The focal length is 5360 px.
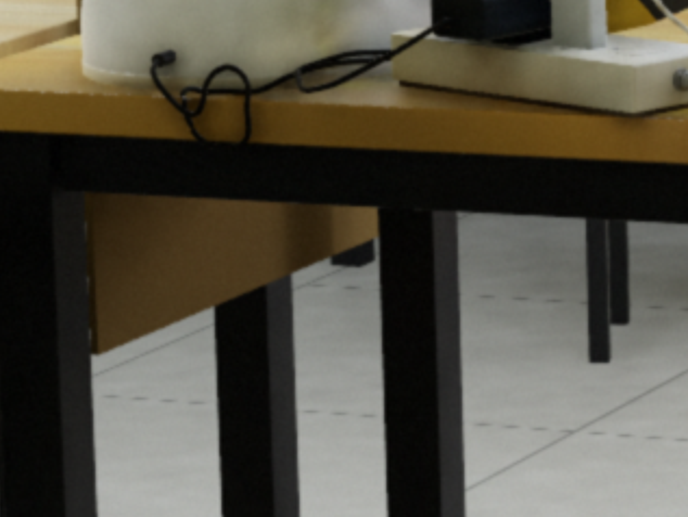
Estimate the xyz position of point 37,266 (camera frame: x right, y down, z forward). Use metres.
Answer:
(-0.174, 0.004, 3.039)

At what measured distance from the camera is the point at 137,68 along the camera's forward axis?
296.9 cm

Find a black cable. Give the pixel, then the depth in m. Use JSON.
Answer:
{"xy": [315, 66], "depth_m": 2.951}

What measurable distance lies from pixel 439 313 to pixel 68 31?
411mm

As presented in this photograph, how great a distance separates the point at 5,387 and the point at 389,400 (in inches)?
20.17

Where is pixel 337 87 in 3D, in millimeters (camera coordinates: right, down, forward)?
(-4, -94, 2960)

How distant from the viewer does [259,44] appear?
2.949 m

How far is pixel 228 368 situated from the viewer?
3.555 metres

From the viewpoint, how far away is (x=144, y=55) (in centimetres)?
296.7

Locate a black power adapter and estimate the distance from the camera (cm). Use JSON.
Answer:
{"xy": [474, 7], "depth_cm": 286.7}

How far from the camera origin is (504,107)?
287.8cm

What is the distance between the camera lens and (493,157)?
9.571 feet

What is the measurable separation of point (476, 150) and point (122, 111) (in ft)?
0.701

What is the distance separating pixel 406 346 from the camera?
11.519 ft

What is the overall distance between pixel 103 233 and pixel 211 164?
0.265 m

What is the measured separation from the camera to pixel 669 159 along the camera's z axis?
283.0 centimetres
